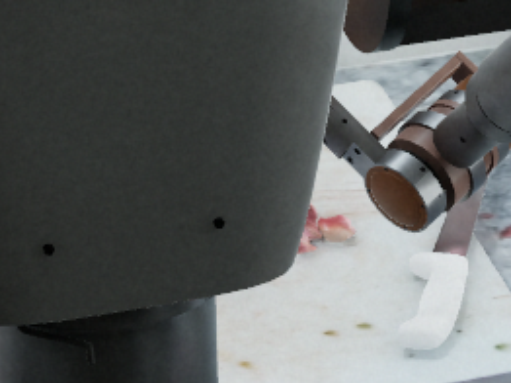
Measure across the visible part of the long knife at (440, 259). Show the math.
Actual size ≈ 4.4 cm
Edges: (415, 254), (468, 265)
Size in the image = √((468 − 415)² + (265 − 254)²) = 54 px
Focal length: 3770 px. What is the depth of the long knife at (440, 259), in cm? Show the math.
Distance = focal length × actual size ÷ size in the image = 3770 × 4.4 ÷ 54 = 307.2 cm
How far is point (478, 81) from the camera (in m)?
2.660
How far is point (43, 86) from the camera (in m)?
2.288
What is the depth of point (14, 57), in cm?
227.2
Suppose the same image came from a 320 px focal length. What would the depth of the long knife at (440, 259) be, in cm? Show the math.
Distance = focal length × actual size ÷ size in the image = 320 × 4.4 ÷ 54 = 26.1 cm
